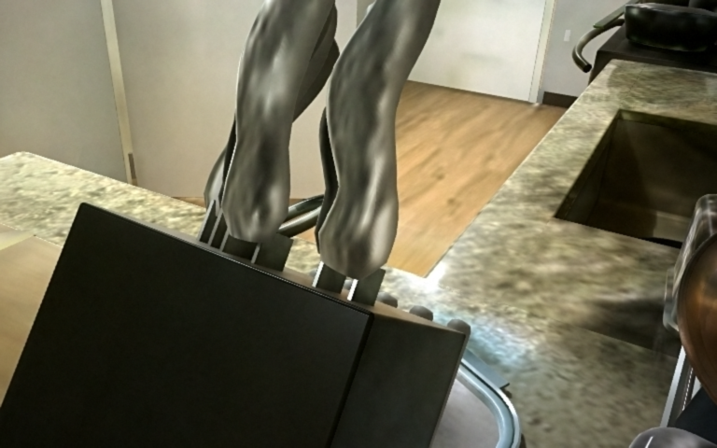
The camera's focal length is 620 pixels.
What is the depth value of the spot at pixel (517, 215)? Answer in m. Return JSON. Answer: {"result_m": 0.715}
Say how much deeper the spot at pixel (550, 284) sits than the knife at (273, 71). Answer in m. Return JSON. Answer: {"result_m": 0.384}
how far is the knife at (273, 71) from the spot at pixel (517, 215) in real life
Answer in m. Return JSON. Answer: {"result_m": 0.554}
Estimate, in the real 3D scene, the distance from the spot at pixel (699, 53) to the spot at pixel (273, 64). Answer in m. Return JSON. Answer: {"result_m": 1.560}
